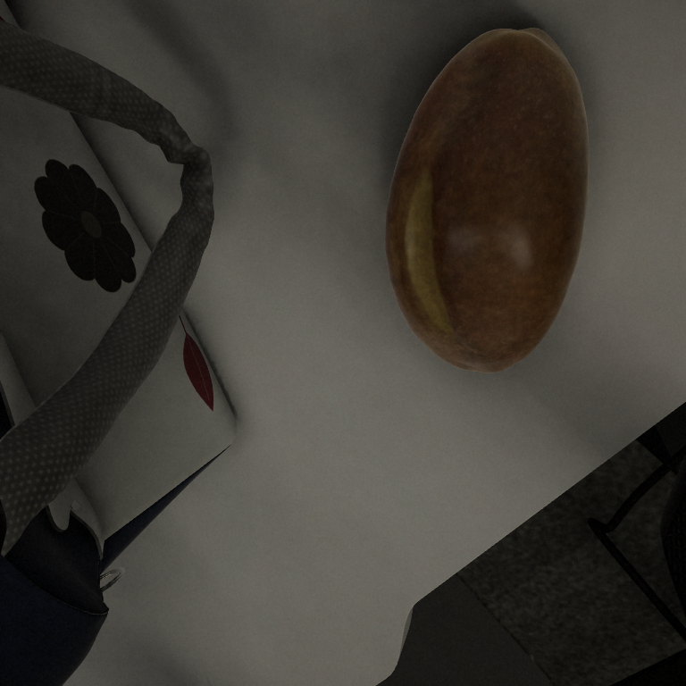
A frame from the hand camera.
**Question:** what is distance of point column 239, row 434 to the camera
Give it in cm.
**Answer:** 37.1 centimeters.

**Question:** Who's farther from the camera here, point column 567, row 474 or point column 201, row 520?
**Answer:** Point column 201, row 520.

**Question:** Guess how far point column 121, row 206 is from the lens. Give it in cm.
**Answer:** 32.7 centimeters.

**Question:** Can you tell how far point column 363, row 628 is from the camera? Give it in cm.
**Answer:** 40.2 centimeters.

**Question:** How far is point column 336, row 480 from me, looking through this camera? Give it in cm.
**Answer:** 36.3 centimeters.

